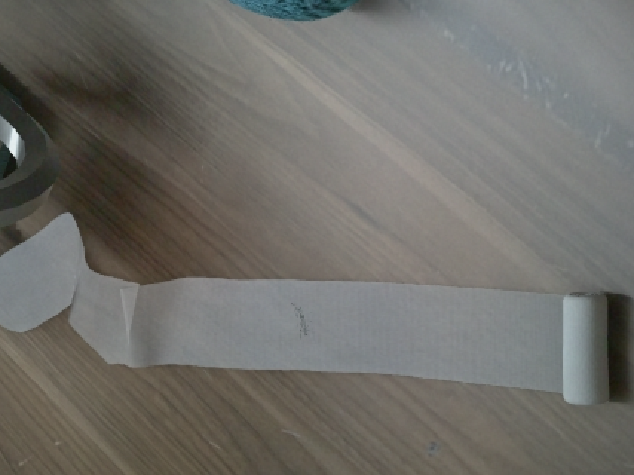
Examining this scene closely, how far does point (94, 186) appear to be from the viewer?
1.34m

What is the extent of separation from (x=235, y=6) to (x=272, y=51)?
0.04 meters

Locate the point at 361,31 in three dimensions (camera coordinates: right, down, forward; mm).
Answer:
(24, -111, 1199)

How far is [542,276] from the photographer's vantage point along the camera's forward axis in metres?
1.14

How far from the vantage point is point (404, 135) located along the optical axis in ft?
3.90

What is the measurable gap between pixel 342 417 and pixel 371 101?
0.584 feet

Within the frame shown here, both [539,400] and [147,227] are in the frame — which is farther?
[147,227]

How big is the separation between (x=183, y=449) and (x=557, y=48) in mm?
356

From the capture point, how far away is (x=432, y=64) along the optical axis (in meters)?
1.17

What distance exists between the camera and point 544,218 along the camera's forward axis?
113.7 centimetres

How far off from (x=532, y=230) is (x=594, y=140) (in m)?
0.06

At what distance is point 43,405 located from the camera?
1388 mm

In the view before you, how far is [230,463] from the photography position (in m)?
1.29

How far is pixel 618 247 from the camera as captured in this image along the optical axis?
1111 mm

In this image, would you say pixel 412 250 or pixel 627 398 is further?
pixel 412 250

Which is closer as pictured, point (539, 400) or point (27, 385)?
point (539, 400)

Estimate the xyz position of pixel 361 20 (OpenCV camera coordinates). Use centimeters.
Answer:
(2.4, -11.7, 119.8)

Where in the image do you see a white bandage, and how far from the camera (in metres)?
(364, 312), 1.215 metres
